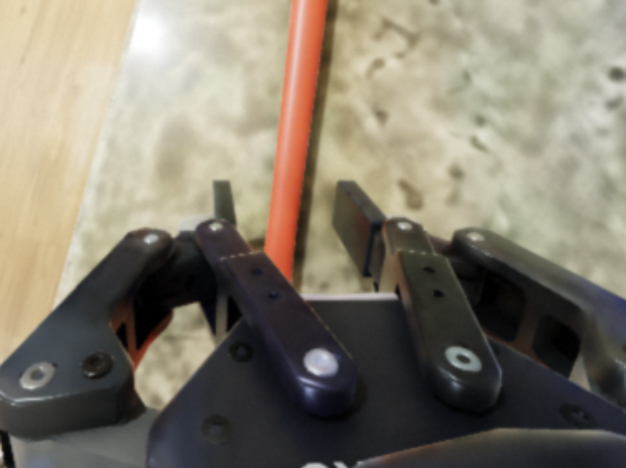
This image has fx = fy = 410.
I want to know how far the red utensil @ (x=291, y=151) is from the camera.
Around 0.178 meters
Determine the distance from the red utensil @ (x=291, y=151) to the spot at (x=62, y=467).
Around 0.135 meters
please estimate depth for the spot at (x=264, y=269)
Around 0.097 meters
